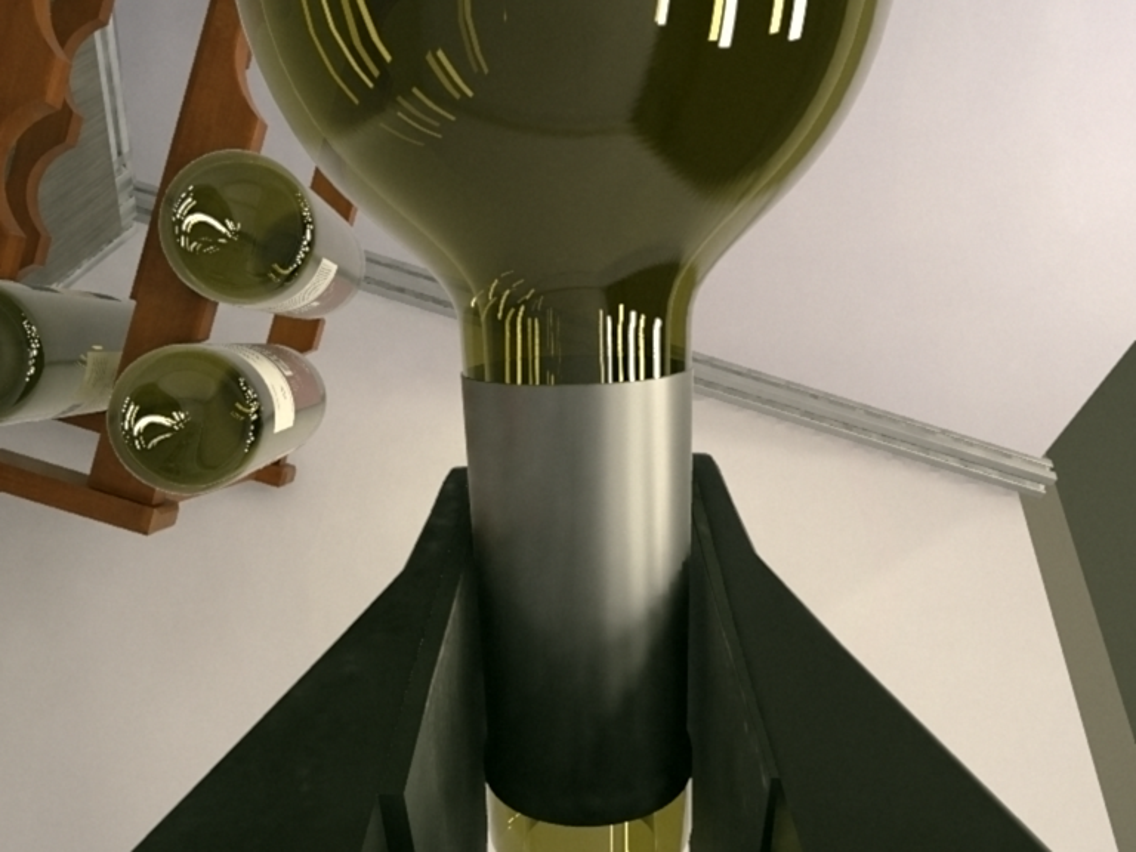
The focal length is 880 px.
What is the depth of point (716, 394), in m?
0.886
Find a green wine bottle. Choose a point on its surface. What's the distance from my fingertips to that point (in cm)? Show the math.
Where the fingertips would meet: pixel (575, 526), depth ≈ 14.3 cm
Green wine bottle: pixel (221, 395), depth ≈ 42.5 cm
Forward = object depth - fingertip depth = 42.5 - 14.3 = 28.2 cm
Right of the fingertips ≈ -16.9 cm
Down from the fingertips ≈ -3.1 cm
Total distance = √(forward² + right² + down²) = √(28.2² + (-16.9)² + (-3.1)²) = 33.0 cm
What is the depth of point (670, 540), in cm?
10.6
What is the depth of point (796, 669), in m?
0.093
